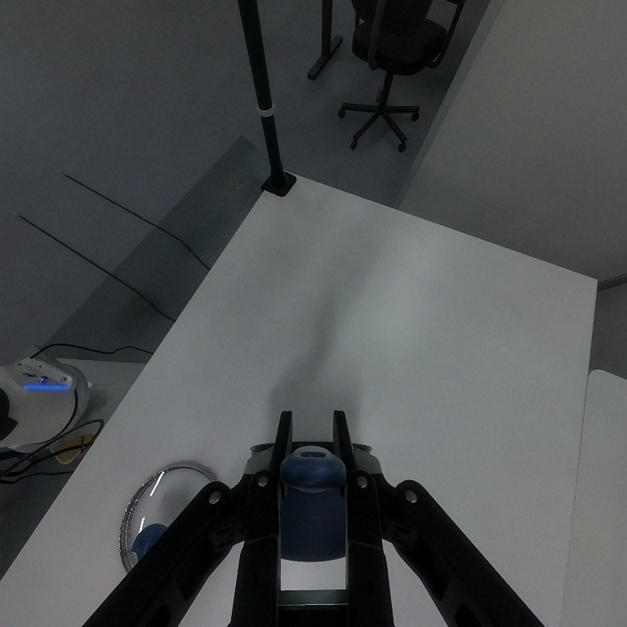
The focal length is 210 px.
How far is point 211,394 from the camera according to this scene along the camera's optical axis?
404 mm

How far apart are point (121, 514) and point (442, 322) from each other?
0.687 meters

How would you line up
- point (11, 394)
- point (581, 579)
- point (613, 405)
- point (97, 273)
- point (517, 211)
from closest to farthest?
point (581, 579) < point (613, 405) < point (11, 394) < point (517, 211) < point (97, 273)

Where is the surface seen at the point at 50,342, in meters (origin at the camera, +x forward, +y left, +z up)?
(1.217, 1.549, -0.170)

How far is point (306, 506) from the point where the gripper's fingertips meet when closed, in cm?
14.3

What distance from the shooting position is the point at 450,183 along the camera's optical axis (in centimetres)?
87.3

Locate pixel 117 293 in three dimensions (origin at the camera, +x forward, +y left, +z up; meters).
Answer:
(1.298, 1.232, 0.126)

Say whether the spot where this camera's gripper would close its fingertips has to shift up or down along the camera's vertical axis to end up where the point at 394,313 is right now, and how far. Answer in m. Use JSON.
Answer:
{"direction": "up", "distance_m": 0.071}

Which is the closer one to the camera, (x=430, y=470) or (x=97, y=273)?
(x=430, y=470)

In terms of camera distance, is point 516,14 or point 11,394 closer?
point 11,394

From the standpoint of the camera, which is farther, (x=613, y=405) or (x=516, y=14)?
(x=516, y=14)

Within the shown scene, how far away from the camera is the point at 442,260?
47.8cm

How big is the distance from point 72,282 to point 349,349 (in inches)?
73.72

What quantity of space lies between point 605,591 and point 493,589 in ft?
1.903

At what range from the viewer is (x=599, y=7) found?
0.442 meters

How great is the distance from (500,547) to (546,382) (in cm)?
29.2

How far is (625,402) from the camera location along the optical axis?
0.388m

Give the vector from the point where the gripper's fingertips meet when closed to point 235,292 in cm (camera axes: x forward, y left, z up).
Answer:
(32.8, 17.4, 11.8)

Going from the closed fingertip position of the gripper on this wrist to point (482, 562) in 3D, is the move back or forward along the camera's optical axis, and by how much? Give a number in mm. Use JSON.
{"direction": "back", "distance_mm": 70}

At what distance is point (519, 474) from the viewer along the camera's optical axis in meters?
0.359

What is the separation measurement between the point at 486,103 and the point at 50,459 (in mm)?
2354

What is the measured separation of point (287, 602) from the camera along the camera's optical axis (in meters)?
0.061

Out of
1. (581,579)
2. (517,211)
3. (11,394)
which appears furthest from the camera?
(517,211)

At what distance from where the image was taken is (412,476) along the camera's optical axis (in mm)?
361

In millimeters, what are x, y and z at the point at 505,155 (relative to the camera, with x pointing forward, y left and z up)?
(716, -666, 547)

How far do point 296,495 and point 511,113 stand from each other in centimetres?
108.8

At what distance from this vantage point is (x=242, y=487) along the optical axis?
0.091 metres
